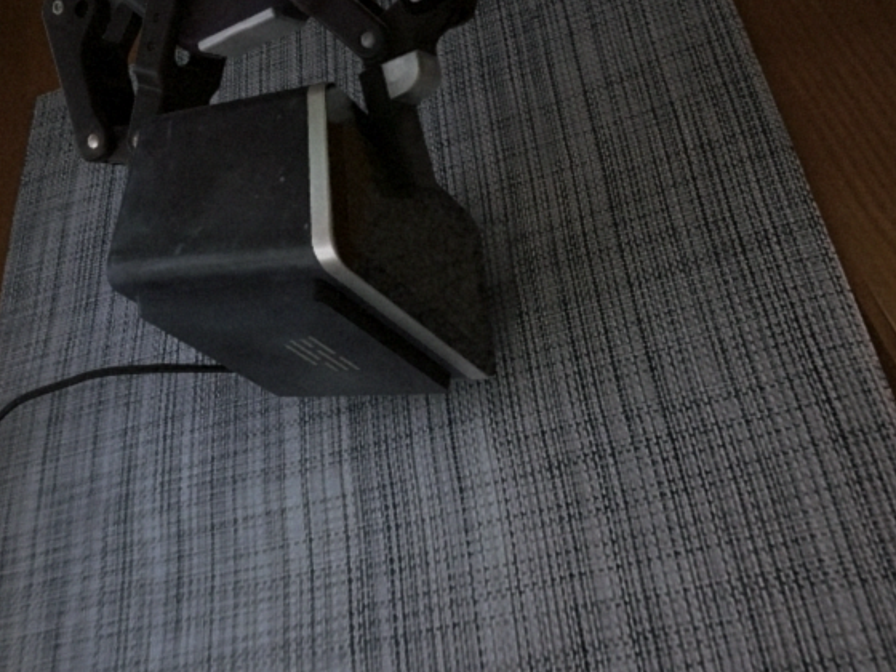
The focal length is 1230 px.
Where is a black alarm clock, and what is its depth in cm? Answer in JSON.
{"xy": [293, 202], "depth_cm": 33.4}
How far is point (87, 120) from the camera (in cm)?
41.4
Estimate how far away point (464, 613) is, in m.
0.377
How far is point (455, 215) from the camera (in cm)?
40.1
